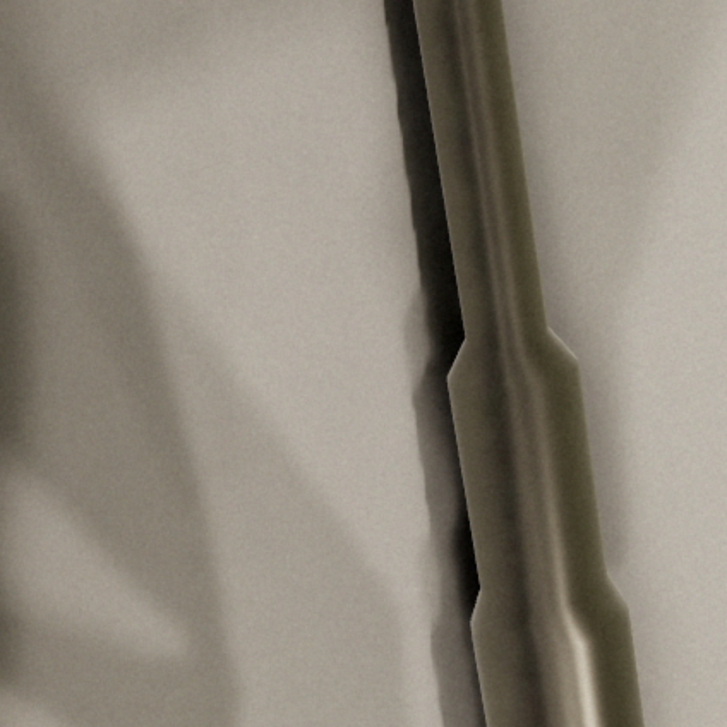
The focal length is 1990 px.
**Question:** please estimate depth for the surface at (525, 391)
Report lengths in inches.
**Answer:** 4.1

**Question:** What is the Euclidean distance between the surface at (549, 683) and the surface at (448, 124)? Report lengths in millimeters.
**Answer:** 31

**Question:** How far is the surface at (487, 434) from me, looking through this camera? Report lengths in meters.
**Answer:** 0.105

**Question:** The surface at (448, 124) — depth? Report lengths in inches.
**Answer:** 4.0

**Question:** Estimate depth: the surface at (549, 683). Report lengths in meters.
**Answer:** 0.108

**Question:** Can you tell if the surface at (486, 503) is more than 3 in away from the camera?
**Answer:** yes

